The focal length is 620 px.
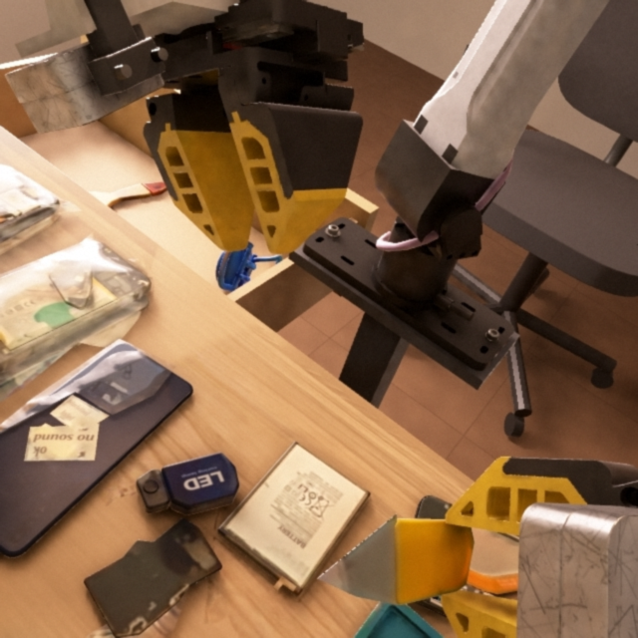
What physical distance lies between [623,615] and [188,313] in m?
0.41

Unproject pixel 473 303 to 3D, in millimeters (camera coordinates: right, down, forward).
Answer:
(140, -14, 563)

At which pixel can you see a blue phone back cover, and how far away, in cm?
(43,485), 35.9 cm

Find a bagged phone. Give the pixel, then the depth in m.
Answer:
[87,307], 0.447 m

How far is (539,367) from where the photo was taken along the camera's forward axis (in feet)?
5.46

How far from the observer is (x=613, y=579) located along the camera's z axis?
0.392 ft

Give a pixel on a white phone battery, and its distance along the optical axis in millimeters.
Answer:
(271, 519), 376 millimeters

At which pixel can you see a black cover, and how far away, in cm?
(137, 575), 33.7 cm

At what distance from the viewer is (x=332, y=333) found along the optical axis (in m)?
1.57

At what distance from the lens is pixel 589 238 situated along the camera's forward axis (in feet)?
4.07

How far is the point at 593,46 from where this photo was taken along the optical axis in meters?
1.42

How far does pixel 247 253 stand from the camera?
2.257ft

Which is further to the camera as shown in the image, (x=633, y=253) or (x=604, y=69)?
(x=604, y=69)

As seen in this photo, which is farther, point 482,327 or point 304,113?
point 482,327

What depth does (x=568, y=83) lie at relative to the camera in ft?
4.82

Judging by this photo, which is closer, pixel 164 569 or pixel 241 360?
pixel 164 569

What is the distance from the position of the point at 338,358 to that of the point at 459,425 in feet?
1.07

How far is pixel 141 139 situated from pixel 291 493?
0.64 metres

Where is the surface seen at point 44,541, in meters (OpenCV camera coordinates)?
(-0.152, 0.123, 0.342)

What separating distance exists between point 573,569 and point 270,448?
0.31m

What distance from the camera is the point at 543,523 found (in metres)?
0.13
